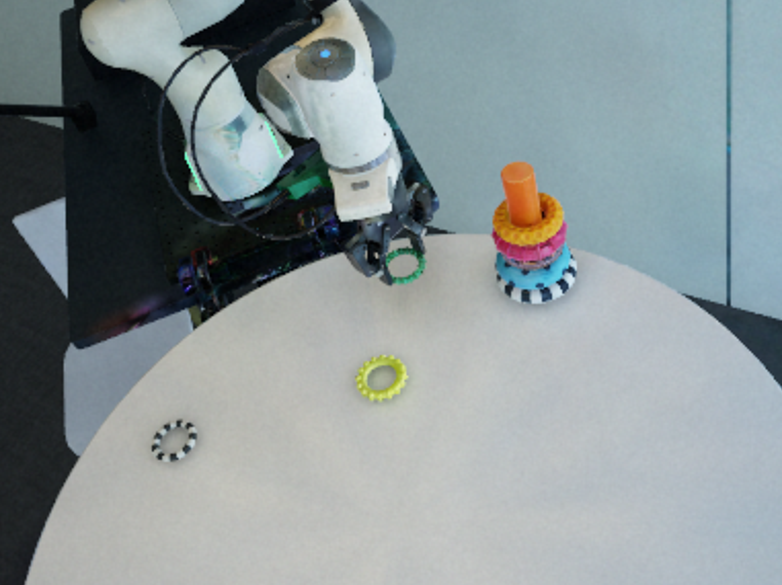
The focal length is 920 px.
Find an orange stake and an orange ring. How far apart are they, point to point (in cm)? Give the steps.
Orange stake: at (526, 198), depth ≈ 111.4 cm
Orange ring: at (555, 224), depth ≈ 113.4 cm
Difference in the image plane ≈ 5.1 cm
Depth difference = 113.4 - 111.4 = 2.0 cm
Distance = sqrt(difference in the image plane^2 + depth difference^2) = sqrt(5.1^2 + 2.0^2) = 5.5 cm
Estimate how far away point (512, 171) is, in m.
1.112
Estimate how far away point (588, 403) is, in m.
1.078
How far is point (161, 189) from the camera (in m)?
1.664
